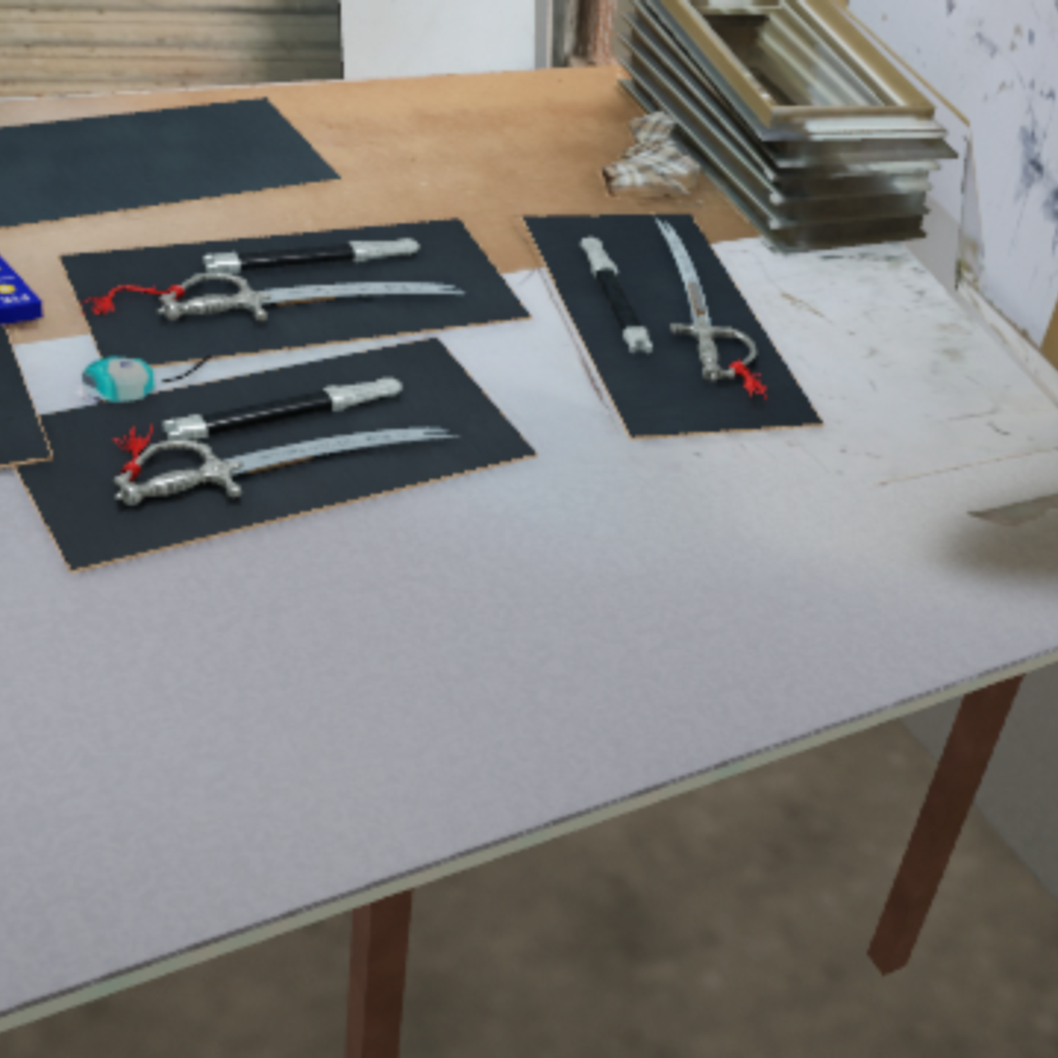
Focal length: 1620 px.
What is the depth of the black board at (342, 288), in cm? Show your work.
Actual size ≈ 52.0 cm
Edge pixels: (82, 313), (502, 274)
Size in pixels = √((502 − 82)² + (313 − 274)²) = 422 px
Distance from the camera = focal length × actual size ÷ size in pixels = 1620 × 52.0 ÷ 422 = 199.6 cm
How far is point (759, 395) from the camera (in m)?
2.06
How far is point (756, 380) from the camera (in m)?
2.04
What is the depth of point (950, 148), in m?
2.38
